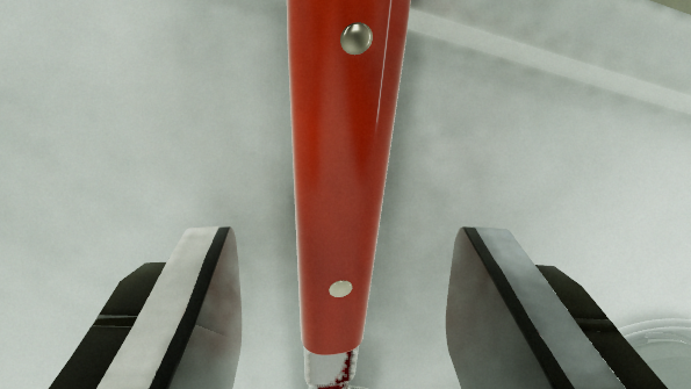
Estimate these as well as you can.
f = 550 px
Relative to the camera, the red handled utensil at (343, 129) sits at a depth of 3.3 in.
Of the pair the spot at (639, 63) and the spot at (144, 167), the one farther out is the spot at (144, 167).
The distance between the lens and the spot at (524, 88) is 4.8 in.
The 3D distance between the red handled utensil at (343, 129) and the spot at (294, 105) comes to 0.3 in.
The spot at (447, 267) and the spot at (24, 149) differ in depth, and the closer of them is the spot at (24, 149).
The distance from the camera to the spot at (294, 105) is 3.3 in.
